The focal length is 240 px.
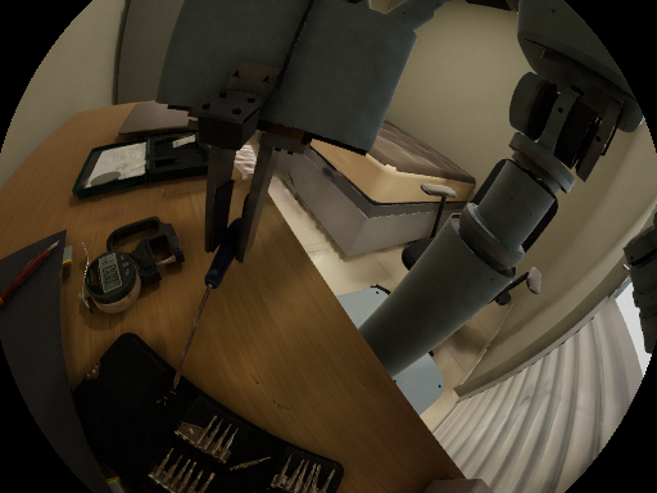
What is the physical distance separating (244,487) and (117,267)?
20.3 centimetres

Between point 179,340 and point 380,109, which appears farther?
point 179,340

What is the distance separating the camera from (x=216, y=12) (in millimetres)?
76

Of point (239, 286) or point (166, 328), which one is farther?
point (239, 286)

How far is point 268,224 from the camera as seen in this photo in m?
0.30

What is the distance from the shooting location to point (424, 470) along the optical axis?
0.12 metres

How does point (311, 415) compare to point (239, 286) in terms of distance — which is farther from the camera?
point (239, 286)

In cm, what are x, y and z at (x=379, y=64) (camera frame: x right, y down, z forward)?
(2.7, -9.6, 9.7)

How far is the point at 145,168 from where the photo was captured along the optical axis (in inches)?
10.74

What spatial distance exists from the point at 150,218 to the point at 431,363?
0.88 m

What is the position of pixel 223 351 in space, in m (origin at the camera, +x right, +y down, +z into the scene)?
(-0.085, 0.085, 0.166)

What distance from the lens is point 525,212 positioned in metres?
0.25

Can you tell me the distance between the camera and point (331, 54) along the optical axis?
0.10m

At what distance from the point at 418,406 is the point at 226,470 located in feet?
2.27

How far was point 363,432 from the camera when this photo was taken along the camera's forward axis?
14.8cm

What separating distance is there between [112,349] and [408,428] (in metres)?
0.26

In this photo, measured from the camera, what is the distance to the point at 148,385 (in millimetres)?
115

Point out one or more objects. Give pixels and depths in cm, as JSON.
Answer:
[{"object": "white papers", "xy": [123, 159], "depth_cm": 28.2}, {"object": "desk chair", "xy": [408, 258], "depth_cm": 96.2}, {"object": "dark grey digital thickness gauge", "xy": [100, 284], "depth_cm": 13.2}, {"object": "blue screwdriver", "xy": [222, 261], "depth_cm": 15.7}, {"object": "green open carrying case", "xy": [185, 159], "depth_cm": 34.3}]
